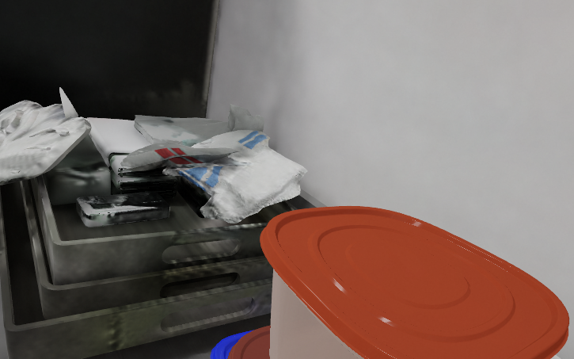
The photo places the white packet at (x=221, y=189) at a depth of 0.447 m.
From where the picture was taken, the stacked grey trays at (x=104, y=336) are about 0.294 m away.
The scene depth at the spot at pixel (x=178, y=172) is 0.441 m.
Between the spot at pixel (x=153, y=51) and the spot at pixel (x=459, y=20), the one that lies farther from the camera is the spot at pixel (x=153, y=51).
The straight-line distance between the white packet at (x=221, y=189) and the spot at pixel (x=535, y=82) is 0.300 m.
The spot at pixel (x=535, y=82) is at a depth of 0.347 m.
